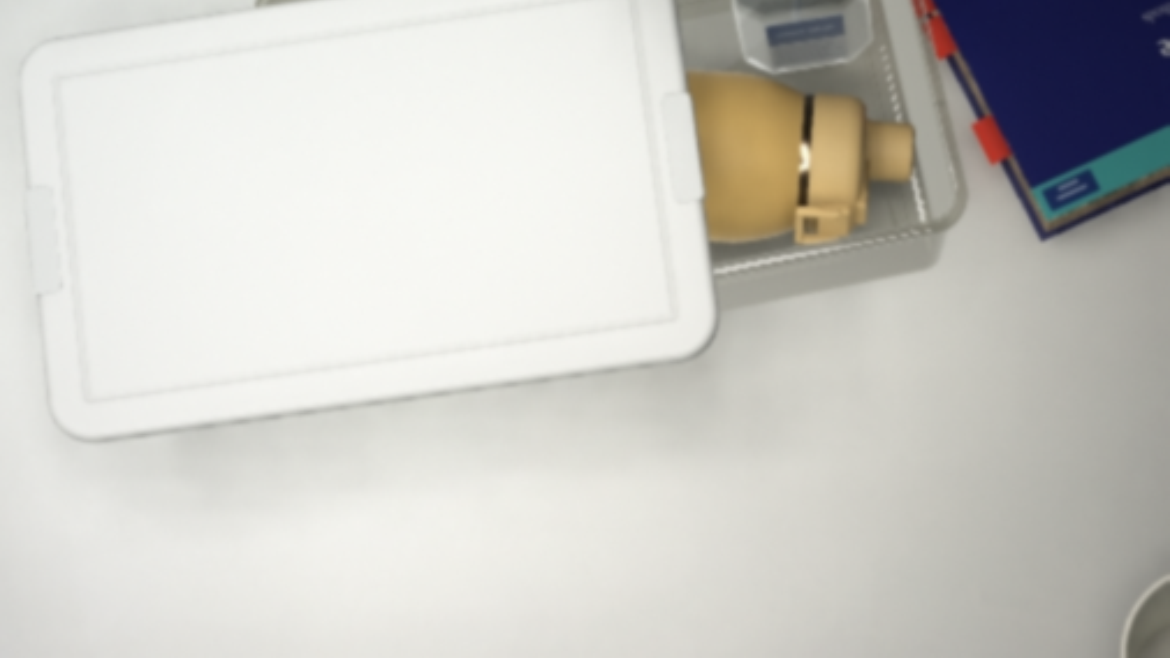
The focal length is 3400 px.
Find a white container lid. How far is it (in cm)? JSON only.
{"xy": [177, 193], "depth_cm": 166.7}
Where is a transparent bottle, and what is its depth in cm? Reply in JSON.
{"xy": [784, 19], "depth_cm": 168.9}
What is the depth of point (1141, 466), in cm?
170.7
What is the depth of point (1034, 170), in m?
1.706
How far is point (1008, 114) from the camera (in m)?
1.714
